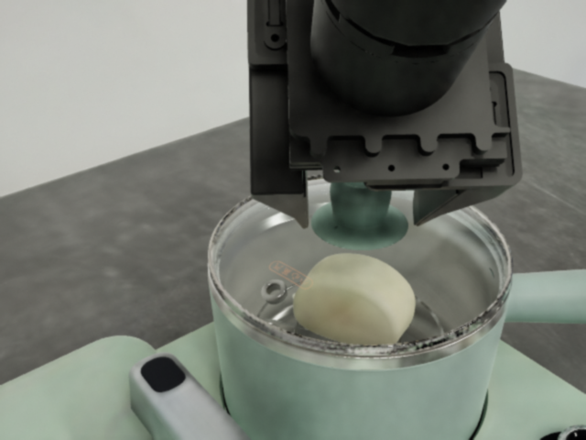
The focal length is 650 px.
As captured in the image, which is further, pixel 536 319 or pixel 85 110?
pixel 85 110

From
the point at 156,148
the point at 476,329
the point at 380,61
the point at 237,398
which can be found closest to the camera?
the point at 380,61

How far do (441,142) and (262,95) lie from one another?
0.242 ft

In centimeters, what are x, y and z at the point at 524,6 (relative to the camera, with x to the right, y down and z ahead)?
(41.5, -38.2, 117.6)

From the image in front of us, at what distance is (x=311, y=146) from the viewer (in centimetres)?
23.5

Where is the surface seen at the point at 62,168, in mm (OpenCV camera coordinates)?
(-257, -58, 729)

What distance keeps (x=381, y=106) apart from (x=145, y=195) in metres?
0.493

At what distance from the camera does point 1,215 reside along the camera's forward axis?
0.654m

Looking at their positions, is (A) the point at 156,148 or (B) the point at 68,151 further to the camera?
(A) the point at 156,148

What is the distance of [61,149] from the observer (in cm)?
72.0

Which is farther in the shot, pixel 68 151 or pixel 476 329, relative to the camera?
pixel 68 151

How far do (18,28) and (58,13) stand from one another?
0.042 meters

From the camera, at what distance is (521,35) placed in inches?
47.54

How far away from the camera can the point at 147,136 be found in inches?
30.83

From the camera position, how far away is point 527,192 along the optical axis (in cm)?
67.9

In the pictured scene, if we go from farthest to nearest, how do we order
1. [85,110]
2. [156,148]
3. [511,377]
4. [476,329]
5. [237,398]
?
[156,148] > [85,110] > [511,377] > [237,398] > [476,329]

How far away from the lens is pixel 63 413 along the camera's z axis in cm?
32.2

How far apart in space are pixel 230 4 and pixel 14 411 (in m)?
0.581

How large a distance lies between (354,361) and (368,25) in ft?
0.496

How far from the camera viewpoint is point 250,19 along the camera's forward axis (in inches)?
10.34

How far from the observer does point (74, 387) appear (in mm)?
337

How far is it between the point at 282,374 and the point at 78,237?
38.1 centimetres

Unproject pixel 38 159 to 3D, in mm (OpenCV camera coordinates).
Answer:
(-274, -66, 707)
